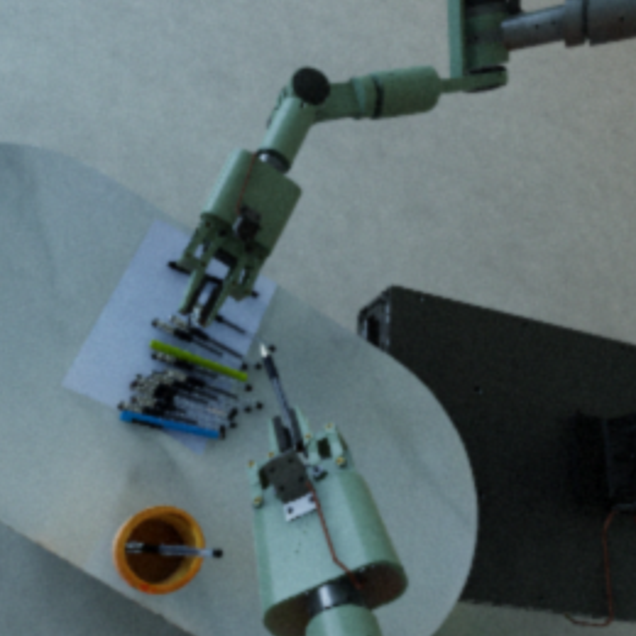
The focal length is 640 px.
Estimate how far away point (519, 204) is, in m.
1.843
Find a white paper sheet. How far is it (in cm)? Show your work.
Position in the image: (140, 306)
Endpoints: (108, 301), (223, 366)
Span in the image = √((223 − 108)² + (366 − 301)²) = 132 px
Real span ≈ 18.6 cm
Depth = focal length × real span ÷ span in the image = 640 × 18.6 ÷ 132 = 90.2 cm
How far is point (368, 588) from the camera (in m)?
0.417
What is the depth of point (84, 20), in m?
1.608
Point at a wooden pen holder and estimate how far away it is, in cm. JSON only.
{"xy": [147, 529], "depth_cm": 79.4}
